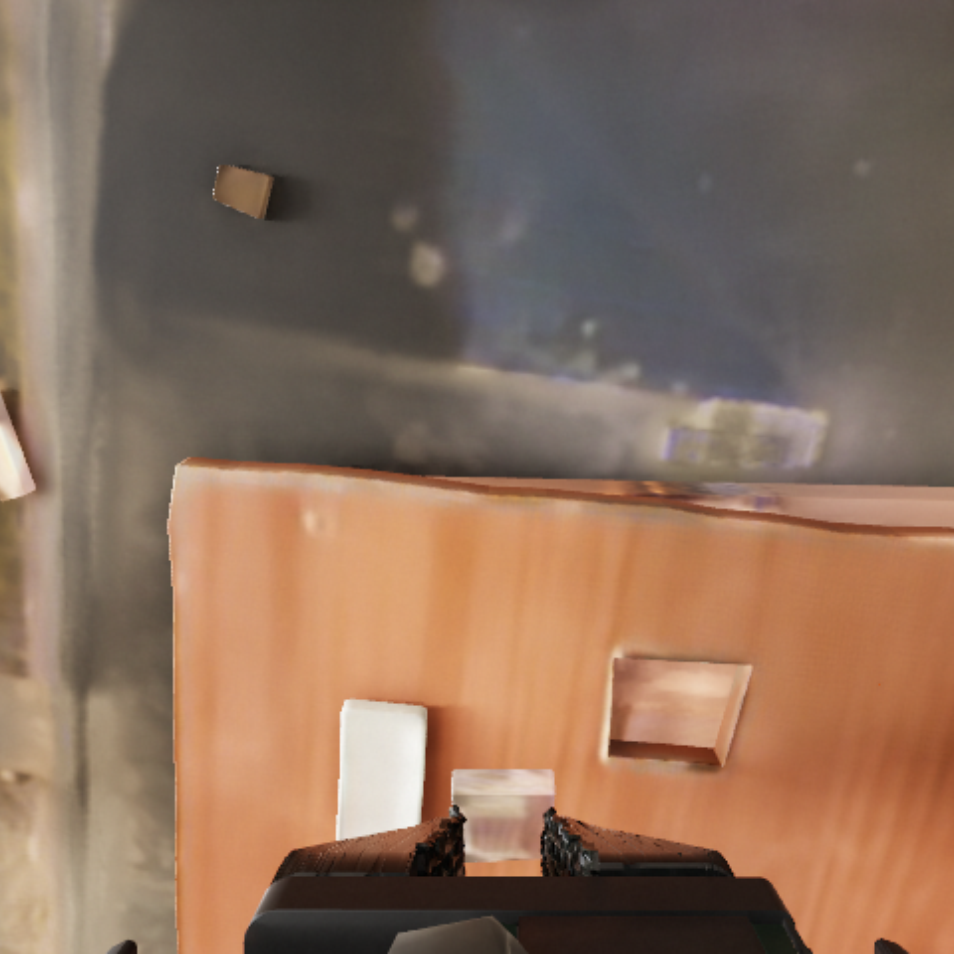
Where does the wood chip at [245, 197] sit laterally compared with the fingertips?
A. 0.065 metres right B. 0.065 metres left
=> B
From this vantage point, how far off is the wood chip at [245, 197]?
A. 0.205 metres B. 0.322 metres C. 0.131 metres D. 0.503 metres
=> A
